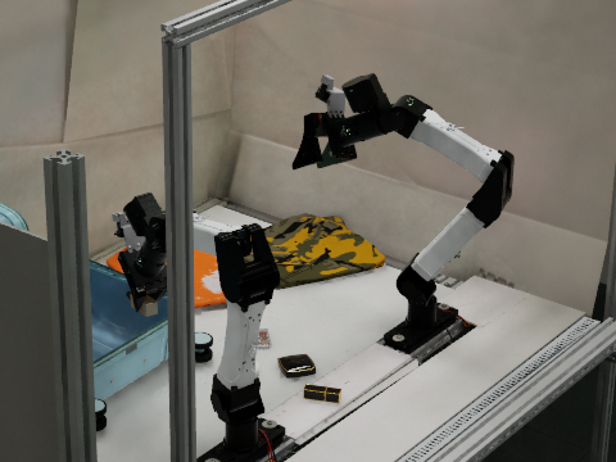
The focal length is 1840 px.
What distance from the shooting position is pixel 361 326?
13.098 feet

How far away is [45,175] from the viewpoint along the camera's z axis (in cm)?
243.1

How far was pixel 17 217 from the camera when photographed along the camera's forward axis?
10.811 feet

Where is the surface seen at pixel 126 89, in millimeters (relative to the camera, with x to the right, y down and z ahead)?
(-416, -325, 4223)

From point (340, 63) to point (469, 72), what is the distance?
0.355 metres

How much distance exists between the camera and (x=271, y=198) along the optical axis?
4540 mm

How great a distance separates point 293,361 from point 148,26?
2.985 ft

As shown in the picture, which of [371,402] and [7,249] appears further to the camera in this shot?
[371,402]

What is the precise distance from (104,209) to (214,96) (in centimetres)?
42.9

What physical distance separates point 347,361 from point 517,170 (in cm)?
62.8

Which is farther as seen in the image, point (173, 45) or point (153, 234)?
point (153, 234)

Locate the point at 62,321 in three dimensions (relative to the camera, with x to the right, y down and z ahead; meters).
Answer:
(-0.338, 0.124, 2.530)

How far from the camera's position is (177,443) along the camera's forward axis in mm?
2873

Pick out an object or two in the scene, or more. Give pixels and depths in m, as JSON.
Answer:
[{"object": "black square compact", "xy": [300, 362], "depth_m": 3.808}]

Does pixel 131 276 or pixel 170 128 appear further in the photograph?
pixel 131 276

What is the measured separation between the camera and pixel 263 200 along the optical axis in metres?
4.553

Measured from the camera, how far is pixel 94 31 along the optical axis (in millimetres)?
4083

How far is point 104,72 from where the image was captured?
4.146 metres
